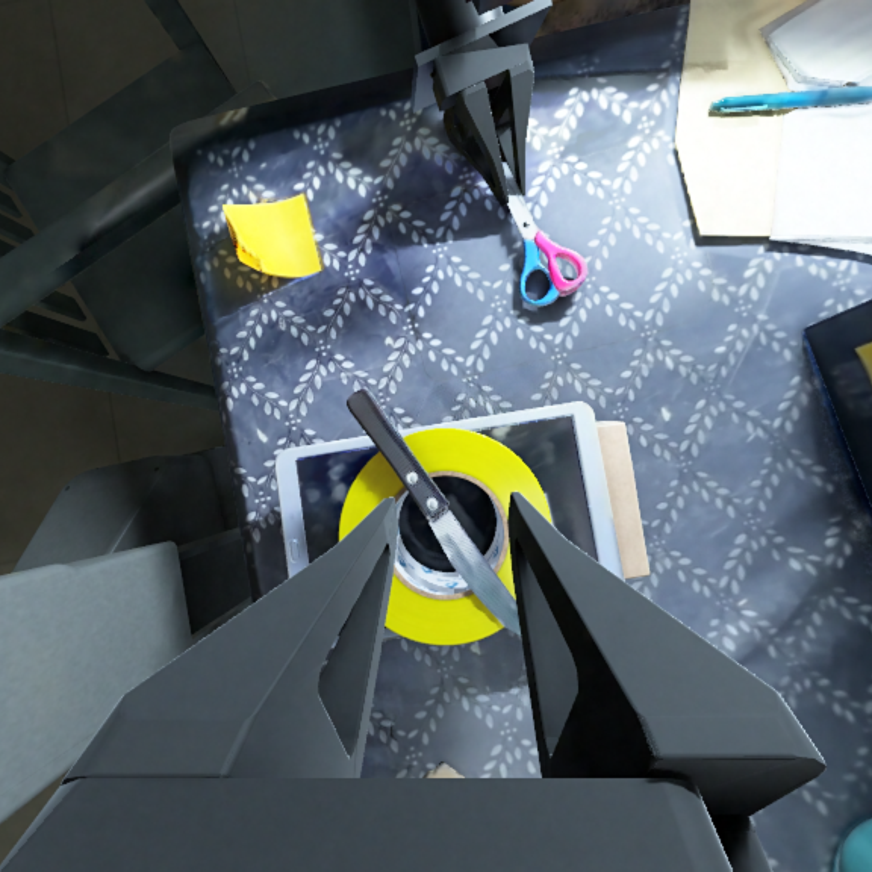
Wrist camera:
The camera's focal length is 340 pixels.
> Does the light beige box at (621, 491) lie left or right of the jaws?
Right.
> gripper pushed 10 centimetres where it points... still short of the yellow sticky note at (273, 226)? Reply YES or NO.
YES.
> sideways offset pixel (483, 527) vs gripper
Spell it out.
Right two centimetres.
